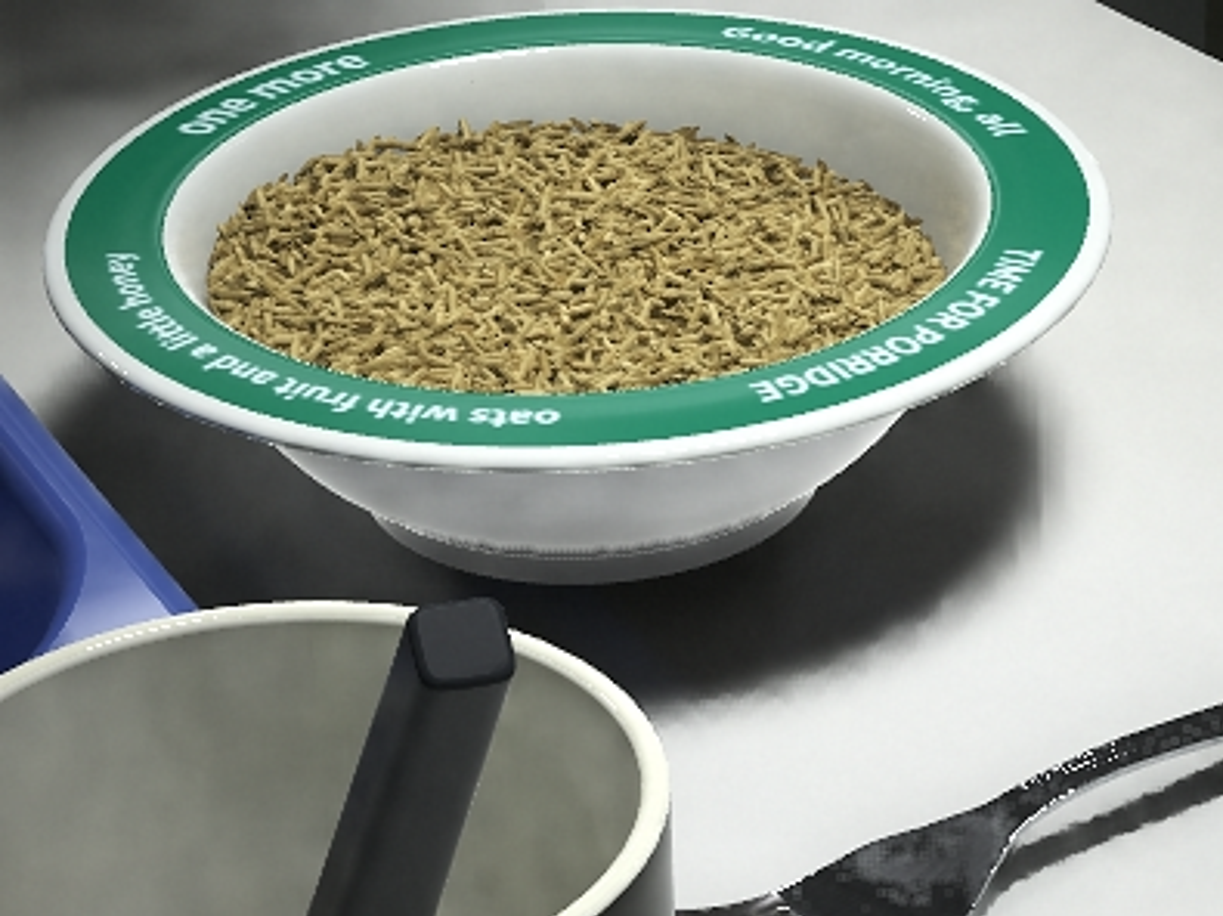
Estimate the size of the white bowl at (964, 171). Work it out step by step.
True span: about 15.7 cm
Edges: (49, 297), (1080, 297)
Span in pixels = 1080 - 49 = 1031 px
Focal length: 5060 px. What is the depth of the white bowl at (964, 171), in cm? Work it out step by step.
Depth = focal length * true span / span in pixels = 5060 * 15.7 / 1031 = 77.1 cm
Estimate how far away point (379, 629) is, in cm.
59.7
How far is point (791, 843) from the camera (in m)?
0.72
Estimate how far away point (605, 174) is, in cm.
83.5
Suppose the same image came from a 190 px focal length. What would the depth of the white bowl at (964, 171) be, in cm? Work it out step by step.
Depth = focal length * true span / span in pixels = 190 * 15.7 / 1031 = 2.9 cm
